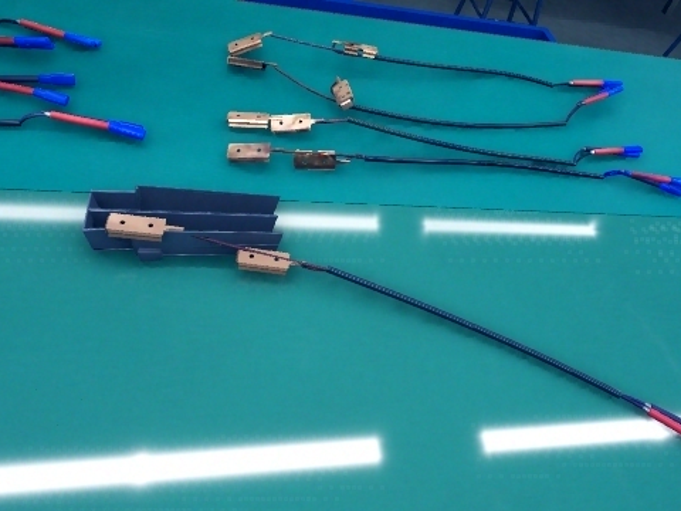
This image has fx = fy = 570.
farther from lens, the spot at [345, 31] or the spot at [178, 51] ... spot at [345, 31]
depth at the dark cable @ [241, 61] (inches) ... 23.1
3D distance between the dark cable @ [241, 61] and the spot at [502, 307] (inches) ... 14.0
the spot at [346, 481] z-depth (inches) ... 13.3
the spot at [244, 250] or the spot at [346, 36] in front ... spot at [244, 250]
